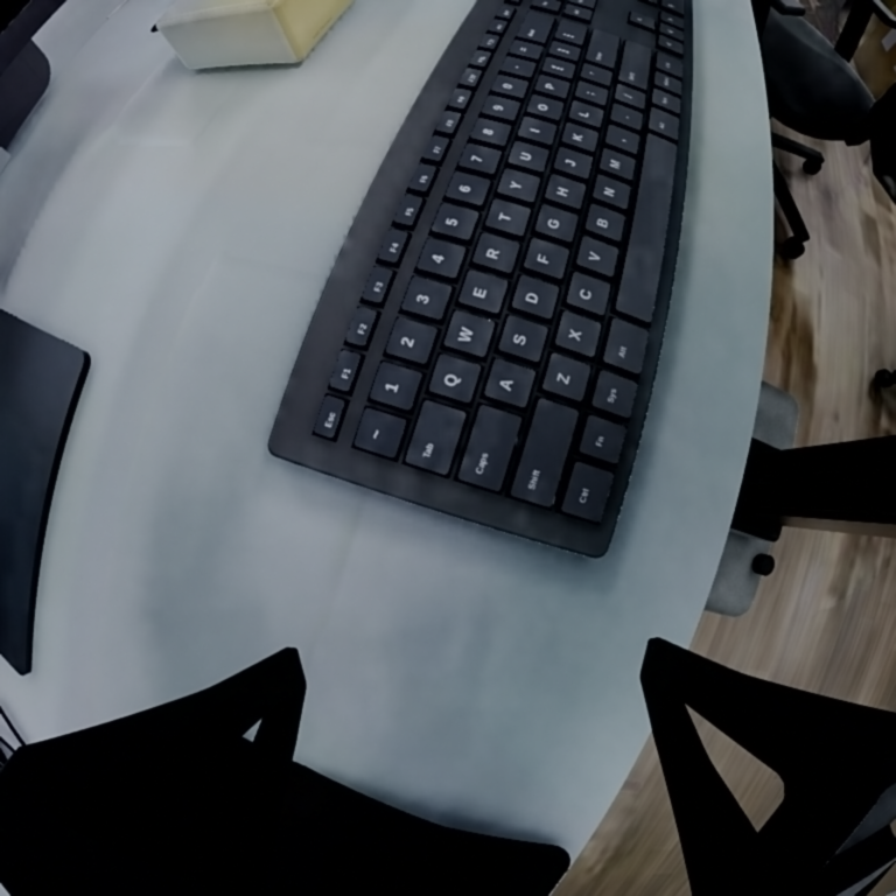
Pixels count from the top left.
forward gap from the jaw tips along the approach axis to the black keyboard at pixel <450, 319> (inches): 3
sideways and up-down fingertip shift to the black keyboard (inches; use signs: + is right and up): (+0, +3)
fingertip aim correction toward the spot at pixel <441, 146> (inches; count right and up as positive): (+0, +6)
Vertical end effector aim correction toward the spot at pixel <440, 139> (wrist cam): up
Euclidean distance to the spot at pixel <490, 511> from fingertips (inches): 3
the spot at pixel <440, 139> horizontal side vs hand: left
end effector approach distance the spot at pixel <440, 139> (inches): 5
